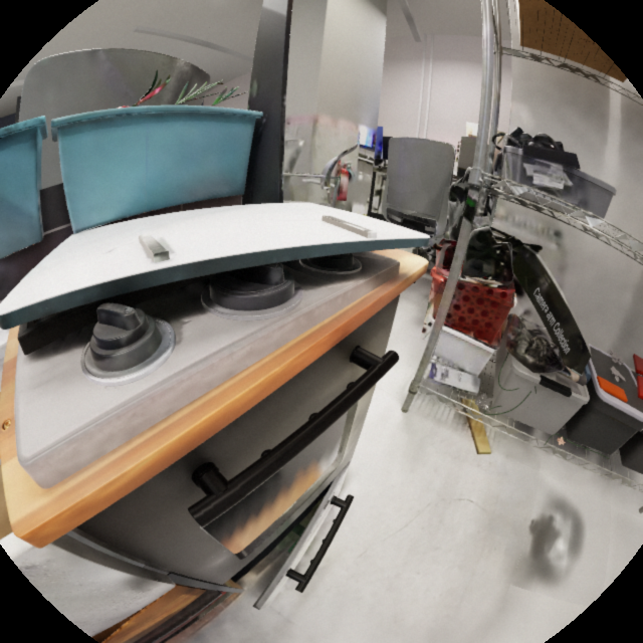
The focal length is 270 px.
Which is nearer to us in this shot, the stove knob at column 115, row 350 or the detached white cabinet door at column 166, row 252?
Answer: The stove knob
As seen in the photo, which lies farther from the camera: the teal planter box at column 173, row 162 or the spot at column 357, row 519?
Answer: The spot at column 357, row 519
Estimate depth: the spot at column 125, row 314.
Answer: 3.4 inches
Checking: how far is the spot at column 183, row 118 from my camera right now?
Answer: 8.2 inches
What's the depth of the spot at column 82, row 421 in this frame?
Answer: 2.5 inches
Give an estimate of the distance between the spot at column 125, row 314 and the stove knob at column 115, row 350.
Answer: 0.6 inches
